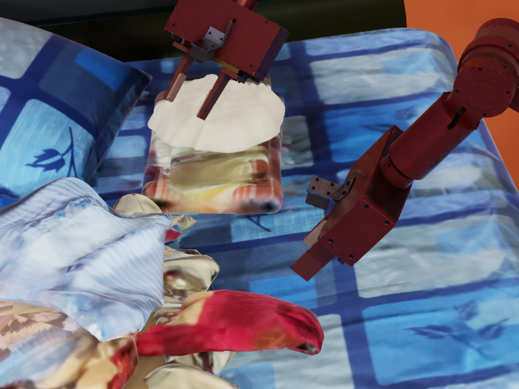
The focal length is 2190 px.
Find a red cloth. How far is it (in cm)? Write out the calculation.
Position in the image: (225, 318)
Edge pixels: (163, 323), (319, 322)
Size in pixels = √((319 − 163)² + (323 − 322)²) = 156 px
Actual size ≈ 18.1 cm
Distance from the camera = focal length × actual size ÷ size in pixels = 2190 × 18.1 ÷ 156 = 254.1 cm
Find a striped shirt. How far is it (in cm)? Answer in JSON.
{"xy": [68, 264], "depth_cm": 256.5}
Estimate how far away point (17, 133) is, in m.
3.082
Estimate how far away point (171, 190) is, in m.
2.912
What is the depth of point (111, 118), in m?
3.179
